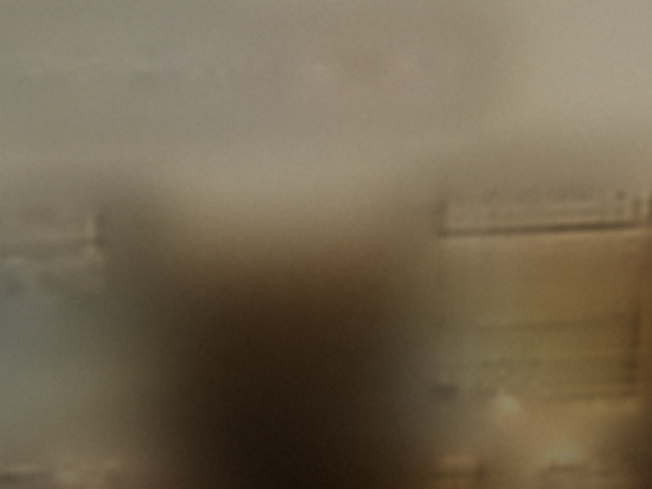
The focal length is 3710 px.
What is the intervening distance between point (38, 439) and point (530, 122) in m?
0.554

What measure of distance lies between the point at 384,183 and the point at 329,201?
0.053 metres

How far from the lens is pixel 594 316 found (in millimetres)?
3526

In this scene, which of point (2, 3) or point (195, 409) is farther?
point (195, 409)

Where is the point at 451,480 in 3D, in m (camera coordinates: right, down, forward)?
(0.121, 0.228, 3.590)

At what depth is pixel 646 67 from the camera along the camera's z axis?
3.409m

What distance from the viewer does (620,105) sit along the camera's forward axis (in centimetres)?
342.4

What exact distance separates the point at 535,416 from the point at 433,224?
0.785 ft

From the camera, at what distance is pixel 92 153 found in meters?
3.370

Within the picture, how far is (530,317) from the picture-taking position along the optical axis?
351.7 cm

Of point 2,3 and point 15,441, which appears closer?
point 2,3

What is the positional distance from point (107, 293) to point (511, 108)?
411 millimetres

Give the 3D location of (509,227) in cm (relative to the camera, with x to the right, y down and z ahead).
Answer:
(17.1, -1.6, 346.8)

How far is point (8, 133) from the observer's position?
3.349 metres

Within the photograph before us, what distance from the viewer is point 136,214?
340.6cm

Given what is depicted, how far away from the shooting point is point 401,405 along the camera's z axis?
11.623ft

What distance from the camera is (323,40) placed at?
3.350 metres

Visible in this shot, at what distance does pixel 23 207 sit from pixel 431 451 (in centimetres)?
48.1

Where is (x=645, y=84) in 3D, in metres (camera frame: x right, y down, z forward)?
(0.294, -0.147, 3.417)

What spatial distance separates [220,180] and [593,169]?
13.75 inches
